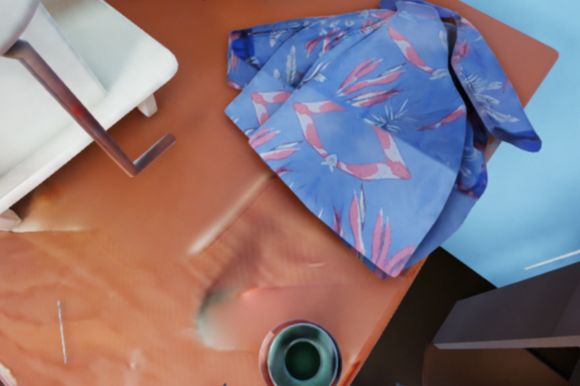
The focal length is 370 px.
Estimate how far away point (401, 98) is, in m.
0.288
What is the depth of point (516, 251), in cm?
75.9
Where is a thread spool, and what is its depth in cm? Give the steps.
Pixel: (312, 372)
Edges: (258, 362), (342, 362)
Size in the image = 342 - 258 = 84 px
Physical size: about 2.9 cm
Depth = focal length * physical size / size in the image = 370 * 2.9 / 84 = 12.8 cm
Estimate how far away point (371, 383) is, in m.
0.834
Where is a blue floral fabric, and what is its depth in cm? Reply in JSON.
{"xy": [362, 158], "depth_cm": 26.5}
